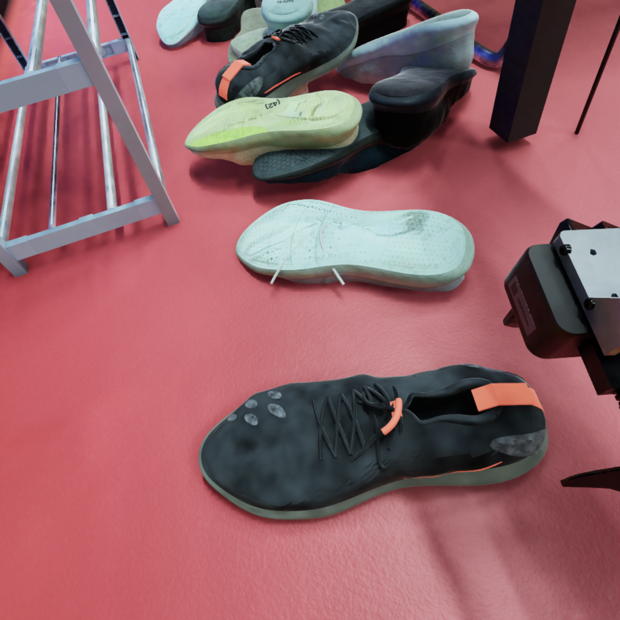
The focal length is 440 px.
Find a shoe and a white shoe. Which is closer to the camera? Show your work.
Shoe: at (379, 57), depth ≈ 66.5 cm
White shoe: at (347, 252), depth ≈ 45.7 cm
Compare the depths: 45.7 < 66.5
Closer to the camera: white shoe
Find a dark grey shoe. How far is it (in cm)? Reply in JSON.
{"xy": [370, 151], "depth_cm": 57.4}
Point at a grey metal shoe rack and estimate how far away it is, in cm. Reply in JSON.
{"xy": [42, 83], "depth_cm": 41.8}
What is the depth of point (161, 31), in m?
0.928
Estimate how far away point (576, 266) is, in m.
0.163
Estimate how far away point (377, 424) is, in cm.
32.4
